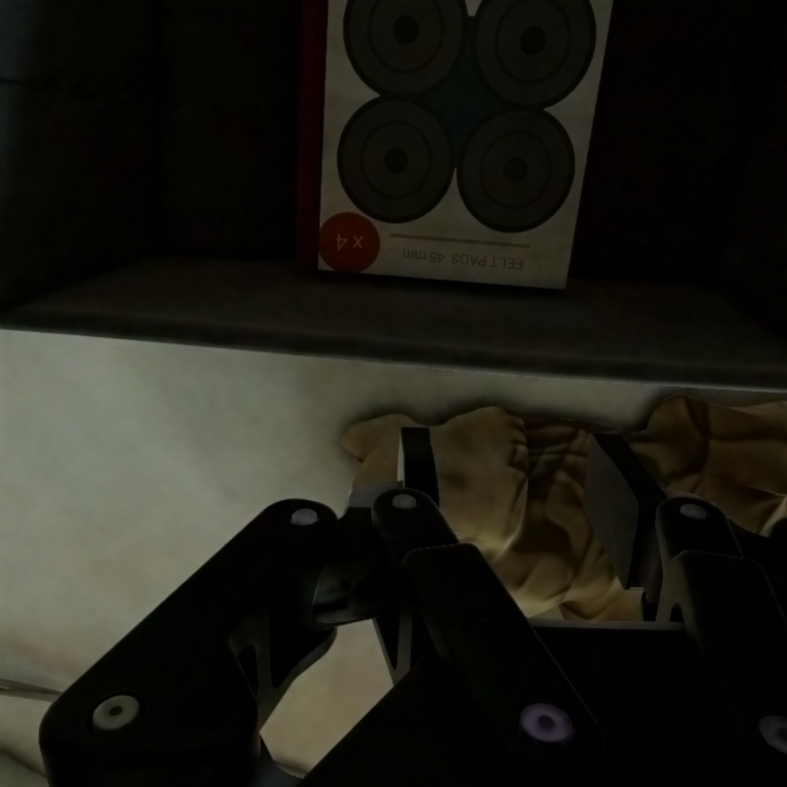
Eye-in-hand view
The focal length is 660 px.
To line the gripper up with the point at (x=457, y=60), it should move 5 mm to the left and 111 mm up.
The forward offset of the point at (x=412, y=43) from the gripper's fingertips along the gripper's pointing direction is 129 mm.
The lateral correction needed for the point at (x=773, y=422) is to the right.
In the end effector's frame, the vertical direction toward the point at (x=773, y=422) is down.
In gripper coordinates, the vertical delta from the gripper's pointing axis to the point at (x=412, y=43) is 117 mm up.
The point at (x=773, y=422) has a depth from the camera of 306 mm.
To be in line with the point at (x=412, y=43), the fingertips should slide 23 mm to the left.
